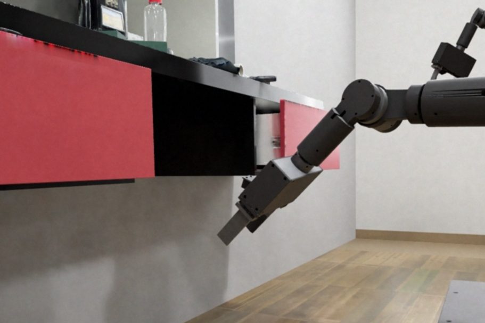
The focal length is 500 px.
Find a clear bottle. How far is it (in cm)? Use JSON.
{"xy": [156, 17], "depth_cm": 153.5}
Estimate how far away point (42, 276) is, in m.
1.446
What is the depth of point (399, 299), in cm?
237.6
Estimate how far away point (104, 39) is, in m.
1.033
